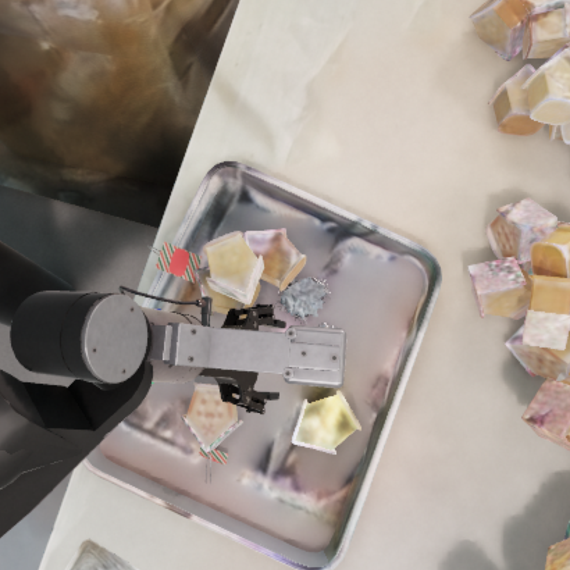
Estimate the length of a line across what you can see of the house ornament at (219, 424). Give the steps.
Real size: about 5.7 cm
Edges: (194, 436), (237, 417)
Size in pixels = sqrt((237 - 194)^2 + (436 - 417)^2) = 47 px
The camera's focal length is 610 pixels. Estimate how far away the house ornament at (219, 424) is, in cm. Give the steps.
Distance from the camera = focal length * real size / size in pixels = 610 * 5.7 / 47 = 74.0 cm
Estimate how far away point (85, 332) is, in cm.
37.3
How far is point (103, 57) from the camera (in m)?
1.043
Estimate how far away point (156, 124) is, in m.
1.259
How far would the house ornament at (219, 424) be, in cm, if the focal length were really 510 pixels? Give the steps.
Distance from the camera = focal length * real size / size in pixels = 510 * 5.7 / 47 = 61.9 cm
